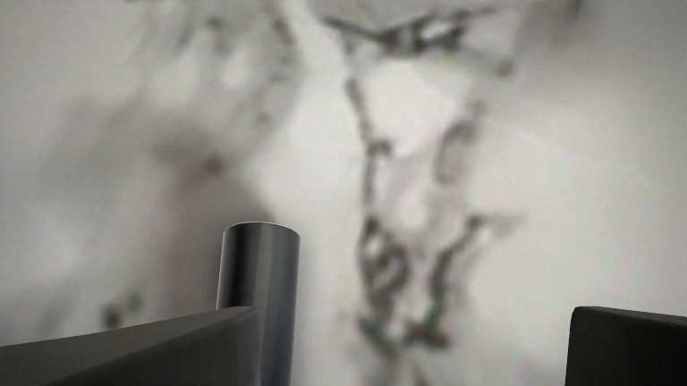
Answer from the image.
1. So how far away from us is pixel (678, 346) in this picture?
5.8 cm
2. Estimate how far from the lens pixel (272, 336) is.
13.2 cm
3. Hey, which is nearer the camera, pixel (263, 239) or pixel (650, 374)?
Pixel (650, 374)
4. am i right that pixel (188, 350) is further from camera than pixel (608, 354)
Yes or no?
No
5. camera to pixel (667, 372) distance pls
6.0 cm
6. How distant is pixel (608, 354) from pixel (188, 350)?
4.0 cm
